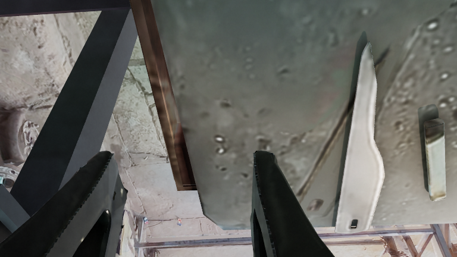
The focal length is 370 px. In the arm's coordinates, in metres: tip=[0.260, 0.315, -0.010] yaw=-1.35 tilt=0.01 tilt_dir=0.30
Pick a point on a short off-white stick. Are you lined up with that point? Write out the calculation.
Short off-white stick: at (438, 179)
Spot straight below the gripper: (200, 36)
Gap right in the image: about 0.124 m
Gap up in the image: about -0.083 m
Image right, in the arm's axes = (cos(yaw), sin(yaw)) = (cos(-1.35), sin(-1.35)) = (0.219, -0.976)
Image up, in the arm's axes = (-sin(yaw), cos(yaw)) = (0.976, 0.219)
Move = gap right * image right + gap up * image up = 0.124 * (0.219, -0.976) + (-0.083) * (0.976, 0.219) = (-0.054, -0.139) m
Goal = tip + move = (0.260, 0.315) + (-0.054, -0.139) = (0.206, 0.176) m
Length of the move = sqrt((-0.054)^2 + (-0.139)^2) = 0.149 m
Lined up (within 0.02 m)? 0.149 >= 0.02, so no
